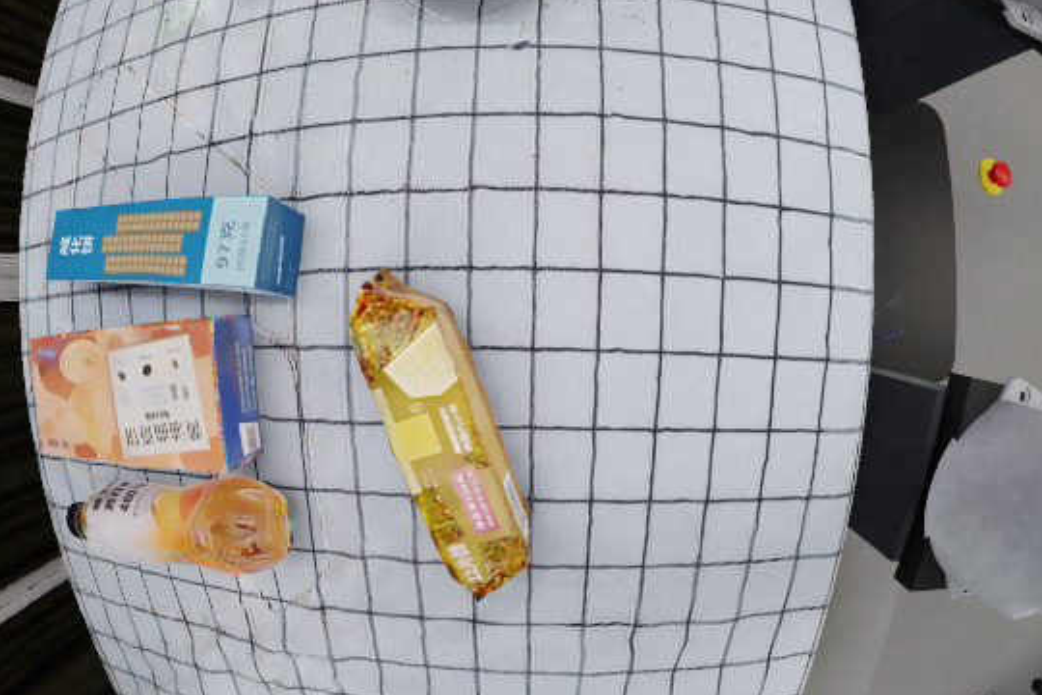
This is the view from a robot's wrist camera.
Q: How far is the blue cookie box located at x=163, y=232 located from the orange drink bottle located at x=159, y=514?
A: 179 millimetres
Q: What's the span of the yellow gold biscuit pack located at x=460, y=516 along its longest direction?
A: 190 millimetres
